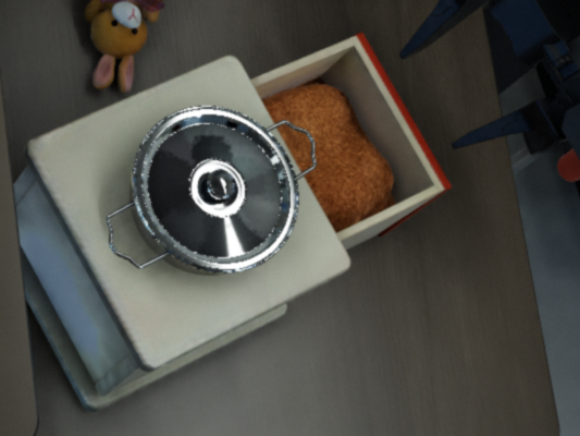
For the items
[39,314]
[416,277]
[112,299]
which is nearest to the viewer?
[112,299]

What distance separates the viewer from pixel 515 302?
1.368 meters

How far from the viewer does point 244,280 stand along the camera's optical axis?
3.834 feet

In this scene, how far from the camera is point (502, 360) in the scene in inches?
53.13

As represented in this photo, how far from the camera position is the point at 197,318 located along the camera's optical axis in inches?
45.28

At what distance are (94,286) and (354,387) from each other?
231 mm

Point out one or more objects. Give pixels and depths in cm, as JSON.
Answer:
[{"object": "silver metal pot", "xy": [138, 218], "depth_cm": 114.3}, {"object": "metal pot lid", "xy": [192, 160], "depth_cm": 114.7}]

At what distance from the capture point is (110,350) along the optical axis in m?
1.183

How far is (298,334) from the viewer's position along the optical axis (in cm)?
129.8

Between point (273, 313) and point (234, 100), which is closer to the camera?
point (234, 100)

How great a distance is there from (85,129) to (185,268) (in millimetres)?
100

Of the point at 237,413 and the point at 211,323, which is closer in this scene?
the point at 211,323

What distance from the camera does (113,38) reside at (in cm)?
129.0

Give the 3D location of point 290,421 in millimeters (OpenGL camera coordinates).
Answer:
(0, -128, -1276)

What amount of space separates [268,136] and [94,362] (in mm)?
175

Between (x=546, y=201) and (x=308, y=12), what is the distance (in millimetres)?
935

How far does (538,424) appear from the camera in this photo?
134.4 centimetres

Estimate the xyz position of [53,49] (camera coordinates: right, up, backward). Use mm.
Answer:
(-152, 108, -1296)
